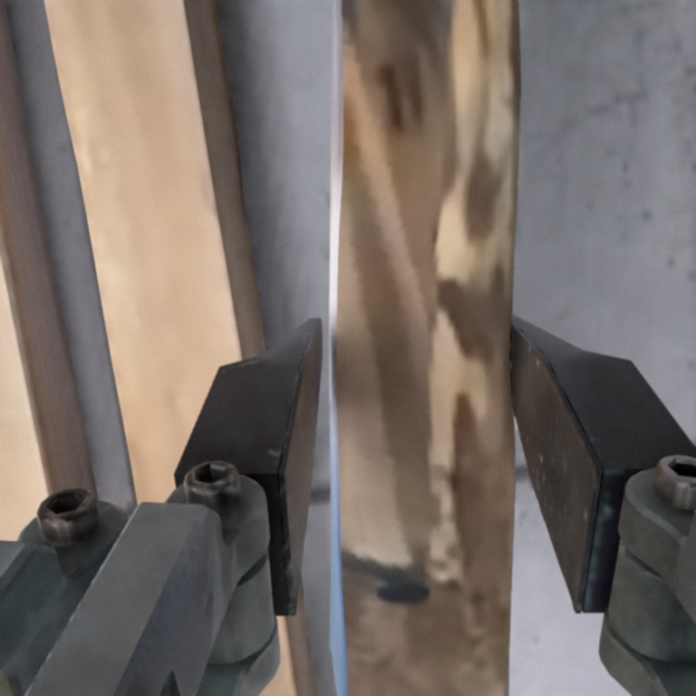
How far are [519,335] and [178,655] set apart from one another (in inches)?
3.09

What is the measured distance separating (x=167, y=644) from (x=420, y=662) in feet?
0.306

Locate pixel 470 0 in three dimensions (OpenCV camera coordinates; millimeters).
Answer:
(19, -53, 110)

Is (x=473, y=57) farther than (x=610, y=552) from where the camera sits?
Yes

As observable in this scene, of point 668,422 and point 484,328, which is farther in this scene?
point 484,328

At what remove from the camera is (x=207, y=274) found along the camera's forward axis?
0.549ft

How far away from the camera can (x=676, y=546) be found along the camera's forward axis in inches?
2.54

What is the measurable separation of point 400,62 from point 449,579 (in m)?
0.087

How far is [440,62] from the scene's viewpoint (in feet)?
0.367

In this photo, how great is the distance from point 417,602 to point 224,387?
0.198ft

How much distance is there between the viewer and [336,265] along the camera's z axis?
0.390ft

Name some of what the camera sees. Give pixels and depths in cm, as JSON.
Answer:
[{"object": "offcut", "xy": [443, 420], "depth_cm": 12.3}]

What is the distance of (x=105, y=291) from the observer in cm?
16.9

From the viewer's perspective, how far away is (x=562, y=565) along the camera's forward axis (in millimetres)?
91

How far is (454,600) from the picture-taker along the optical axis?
0.128 m

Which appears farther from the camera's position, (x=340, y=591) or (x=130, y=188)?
(x=130, y=188)

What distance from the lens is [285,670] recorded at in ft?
0.595

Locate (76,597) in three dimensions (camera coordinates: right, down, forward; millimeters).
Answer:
(-23, 21, 62)
